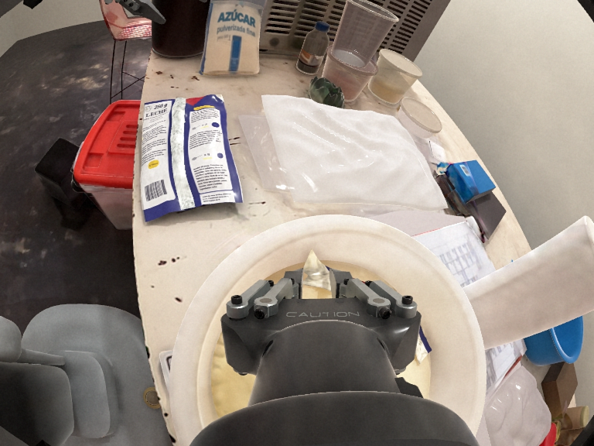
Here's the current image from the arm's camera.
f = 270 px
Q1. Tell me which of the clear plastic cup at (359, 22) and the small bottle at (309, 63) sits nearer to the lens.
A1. The clear plastic cup.

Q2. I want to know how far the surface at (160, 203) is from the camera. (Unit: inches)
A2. 11.8 in.

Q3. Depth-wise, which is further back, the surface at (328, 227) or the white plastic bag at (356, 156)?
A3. The white plastic bag at (356, 156).

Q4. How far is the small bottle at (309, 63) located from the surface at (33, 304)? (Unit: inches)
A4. 53.6 in.

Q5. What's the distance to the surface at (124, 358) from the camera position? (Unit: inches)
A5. 22.9 in.

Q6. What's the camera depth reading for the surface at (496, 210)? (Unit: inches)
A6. 18.7 in.

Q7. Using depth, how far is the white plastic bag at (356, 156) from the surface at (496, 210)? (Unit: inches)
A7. 14.1 in.

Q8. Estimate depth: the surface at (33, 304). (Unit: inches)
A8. 28.3 in.

